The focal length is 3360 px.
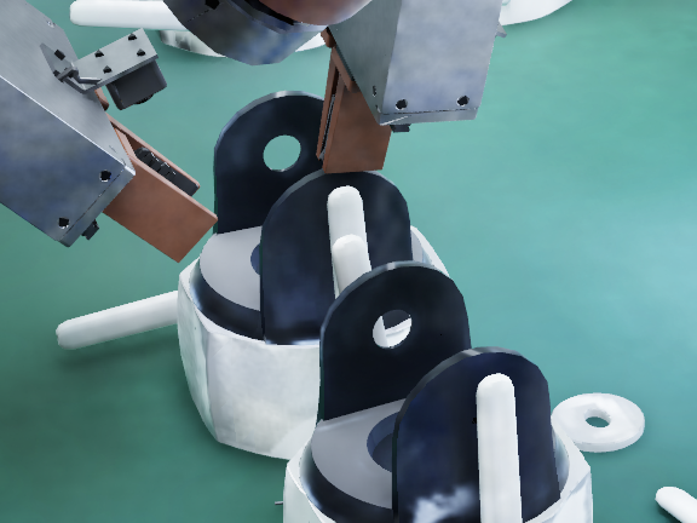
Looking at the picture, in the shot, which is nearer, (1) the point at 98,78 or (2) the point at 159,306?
(1) the point at 98,78

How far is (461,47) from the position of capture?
1.355m

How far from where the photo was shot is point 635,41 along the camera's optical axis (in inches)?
73.55

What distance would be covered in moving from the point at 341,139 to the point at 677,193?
0.319 meters

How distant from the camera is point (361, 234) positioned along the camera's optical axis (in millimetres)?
1461

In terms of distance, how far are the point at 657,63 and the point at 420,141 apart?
0.507 ft

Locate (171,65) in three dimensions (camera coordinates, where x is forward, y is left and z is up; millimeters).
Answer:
(1862, 98, 108)

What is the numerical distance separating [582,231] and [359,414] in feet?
0.988

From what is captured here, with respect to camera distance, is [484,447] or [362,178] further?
[362,178]

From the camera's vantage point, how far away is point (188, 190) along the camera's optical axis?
1498mm

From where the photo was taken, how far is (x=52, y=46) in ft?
4.802

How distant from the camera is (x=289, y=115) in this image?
153.9 cm

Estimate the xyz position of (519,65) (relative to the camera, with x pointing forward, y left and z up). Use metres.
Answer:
(1.848, -0.094, 0.107)

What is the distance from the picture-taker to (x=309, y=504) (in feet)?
4.567

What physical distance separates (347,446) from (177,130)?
431 mm

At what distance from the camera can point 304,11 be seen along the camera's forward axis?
1.022 m

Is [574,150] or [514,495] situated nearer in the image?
[514,495]
